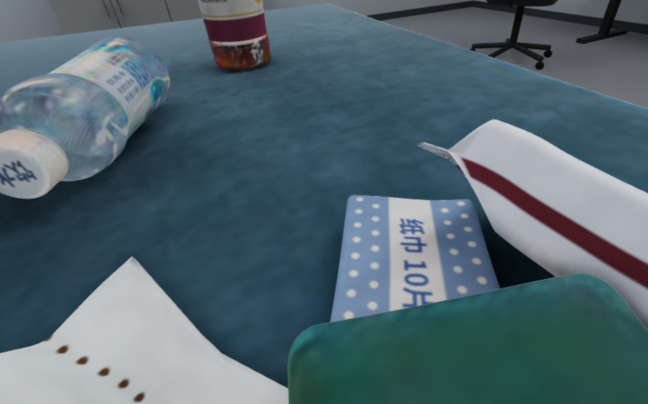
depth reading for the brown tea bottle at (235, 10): 340 millimetres
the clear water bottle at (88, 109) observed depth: 191 millimetres
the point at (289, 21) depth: 604 millimetres
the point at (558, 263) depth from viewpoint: 78 millimetres
